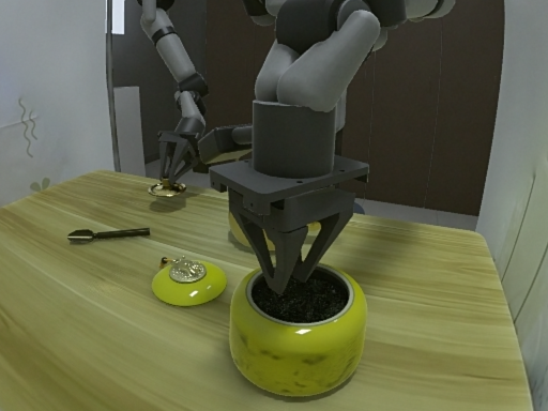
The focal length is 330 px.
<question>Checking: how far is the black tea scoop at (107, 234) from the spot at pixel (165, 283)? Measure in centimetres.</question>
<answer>18.7 cm</answer>
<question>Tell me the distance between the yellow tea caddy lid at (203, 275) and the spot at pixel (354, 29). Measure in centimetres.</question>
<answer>33.2 cm</answer>
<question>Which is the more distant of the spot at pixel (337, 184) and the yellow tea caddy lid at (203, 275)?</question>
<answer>The spot at pixel (337, 184)</answer>
